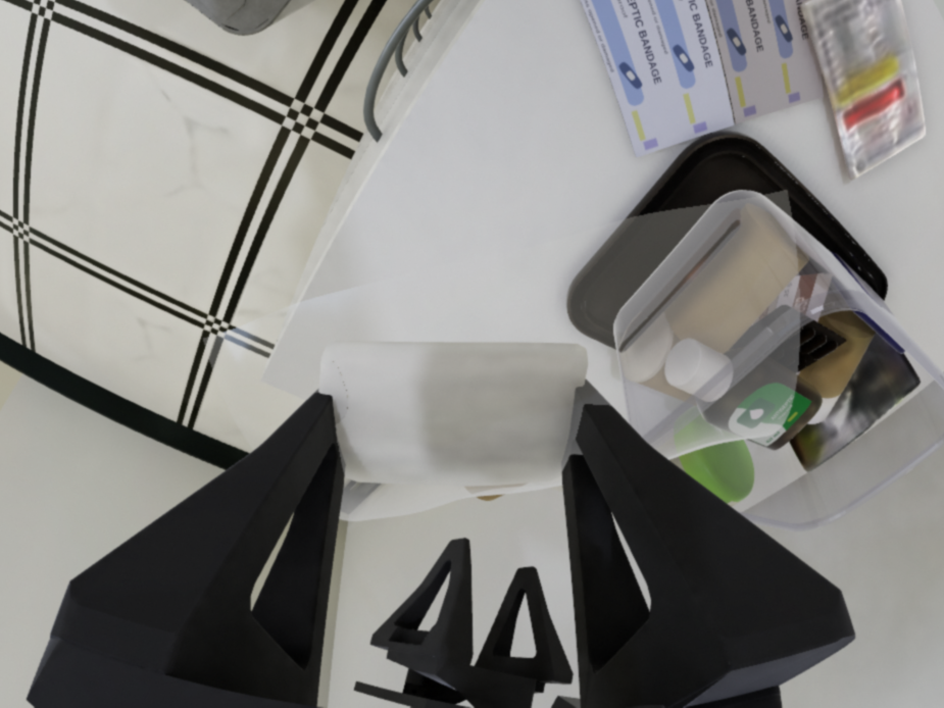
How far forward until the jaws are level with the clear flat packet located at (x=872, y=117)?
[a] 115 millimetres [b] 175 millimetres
[a]
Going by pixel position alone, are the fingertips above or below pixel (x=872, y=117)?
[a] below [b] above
[a]
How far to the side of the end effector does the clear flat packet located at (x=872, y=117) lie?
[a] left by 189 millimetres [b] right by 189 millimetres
[b]
